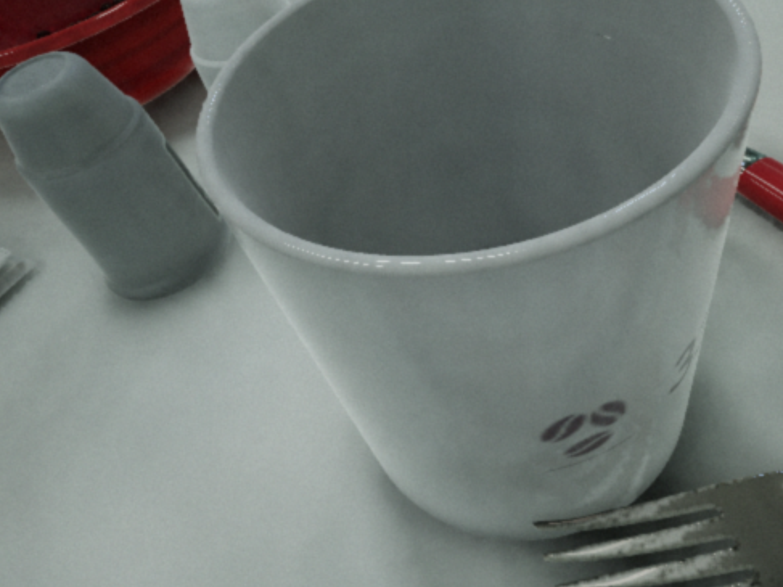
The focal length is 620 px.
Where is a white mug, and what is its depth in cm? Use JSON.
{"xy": [465, 274], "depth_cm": 6.4}
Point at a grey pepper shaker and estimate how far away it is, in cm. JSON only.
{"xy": [108, 143], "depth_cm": 17.0}
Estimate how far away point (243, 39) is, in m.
0.184
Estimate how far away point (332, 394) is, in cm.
16.7
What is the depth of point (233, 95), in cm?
10.0
